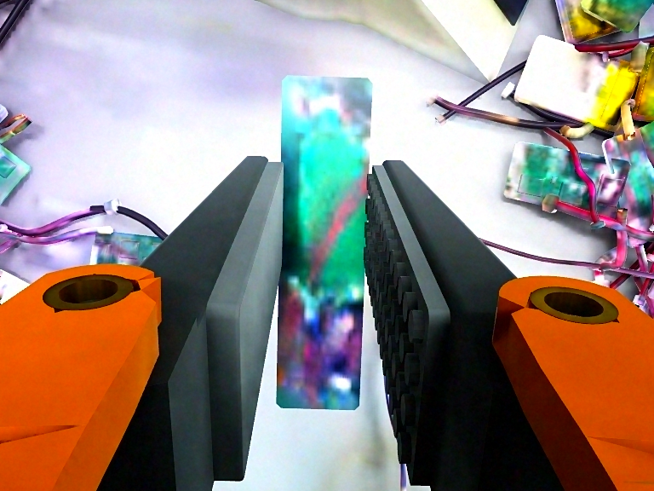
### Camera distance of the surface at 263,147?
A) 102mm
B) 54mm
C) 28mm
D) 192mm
D

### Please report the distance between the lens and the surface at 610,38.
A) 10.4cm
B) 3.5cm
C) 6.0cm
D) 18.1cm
D

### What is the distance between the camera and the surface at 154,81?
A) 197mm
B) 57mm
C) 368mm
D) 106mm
A

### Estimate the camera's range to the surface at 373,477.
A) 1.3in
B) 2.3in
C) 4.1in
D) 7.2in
D

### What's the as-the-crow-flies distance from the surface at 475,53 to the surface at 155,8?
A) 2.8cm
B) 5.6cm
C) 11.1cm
C

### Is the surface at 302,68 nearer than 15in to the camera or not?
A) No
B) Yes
B

